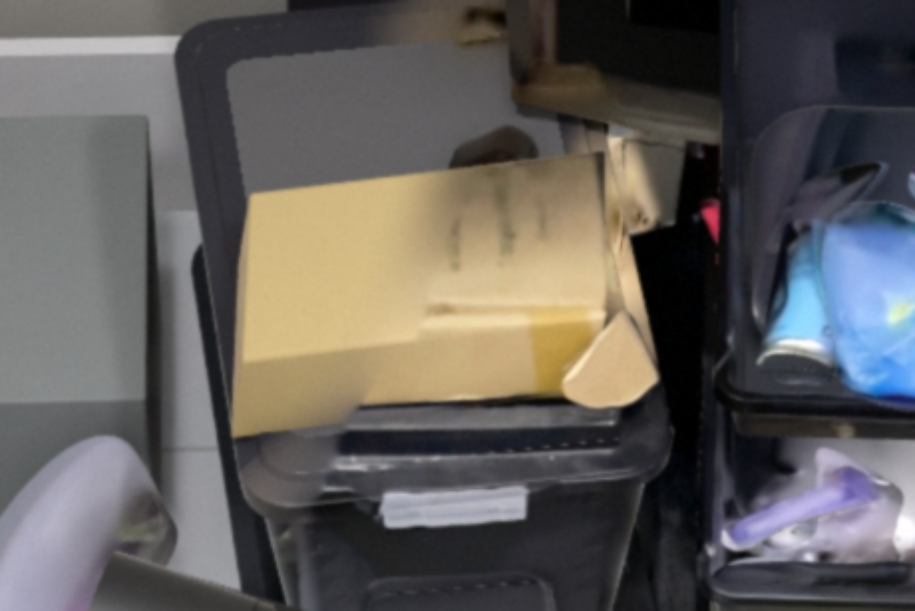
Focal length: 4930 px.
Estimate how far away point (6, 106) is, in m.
4.126
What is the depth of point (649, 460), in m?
3.408
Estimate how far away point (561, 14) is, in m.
3.597
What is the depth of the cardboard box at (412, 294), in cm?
338.9
